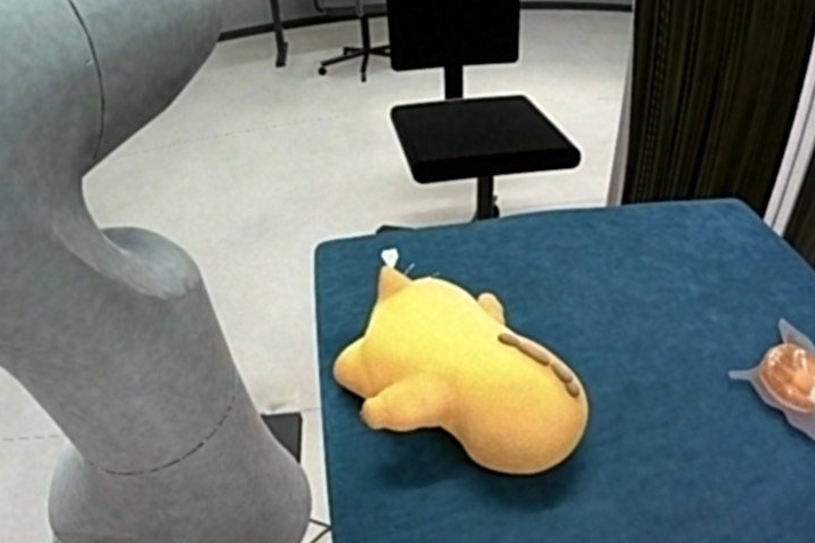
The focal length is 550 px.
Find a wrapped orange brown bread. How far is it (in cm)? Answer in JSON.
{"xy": [799, 389], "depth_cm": 41.5}
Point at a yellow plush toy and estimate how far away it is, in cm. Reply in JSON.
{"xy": [431, 341], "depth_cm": 38.8}
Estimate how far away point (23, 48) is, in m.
0.124
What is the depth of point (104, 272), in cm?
18.0
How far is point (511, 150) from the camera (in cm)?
130.4
